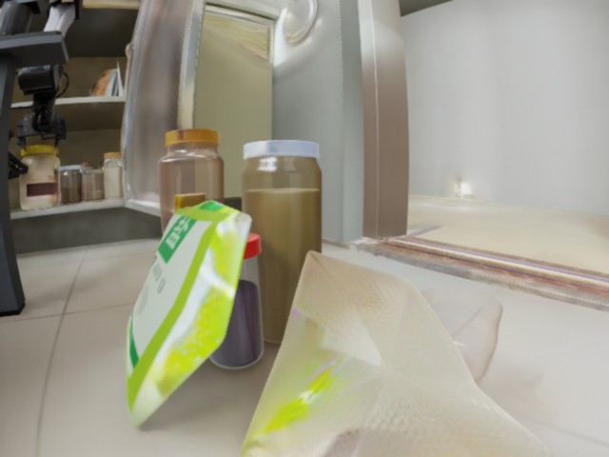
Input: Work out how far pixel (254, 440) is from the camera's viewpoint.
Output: about 0.131 meters
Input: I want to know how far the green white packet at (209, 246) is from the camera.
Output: about 0.160 meters
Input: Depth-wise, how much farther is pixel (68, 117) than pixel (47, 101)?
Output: about 0.296 meters
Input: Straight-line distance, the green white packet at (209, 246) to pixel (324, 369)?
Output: about 0.096 meters
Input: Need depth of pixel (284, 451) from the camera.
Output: about 0.118 meters
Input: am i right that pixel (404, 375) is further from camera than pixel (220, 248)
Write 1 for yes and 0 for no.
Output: 0
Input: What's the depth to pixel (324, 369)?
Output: about 0.148 meters
